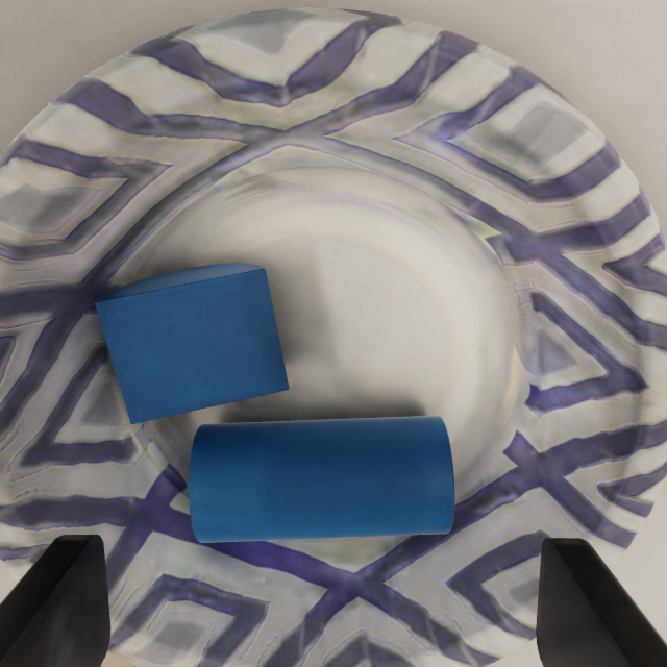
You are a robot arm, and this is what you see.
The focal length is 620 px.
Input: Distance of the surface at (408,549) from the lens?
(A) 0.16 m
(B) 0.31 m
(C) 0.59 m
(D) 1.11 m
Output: (A) 0.16 m
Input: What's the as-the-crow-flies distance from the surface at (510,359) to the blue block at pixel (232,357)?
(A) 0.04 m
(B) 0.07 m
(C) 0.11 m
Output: (B) 0.07 m
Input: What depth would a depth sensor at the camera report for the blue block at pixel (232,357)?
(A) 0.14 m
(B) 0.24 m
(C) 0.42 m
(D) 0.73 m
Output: (A) 0.14 m
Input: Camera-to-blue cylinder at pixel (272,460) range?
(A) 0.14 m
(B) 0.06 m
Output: (A) 0.14 m
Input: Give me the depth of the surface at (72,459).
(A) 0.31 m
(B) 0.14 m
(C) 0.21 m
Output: (B) 0.14 m
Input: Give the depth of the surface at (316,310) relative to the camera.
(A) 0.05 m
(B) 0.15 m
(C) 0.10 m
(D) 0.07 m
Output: (B) 0.15 m
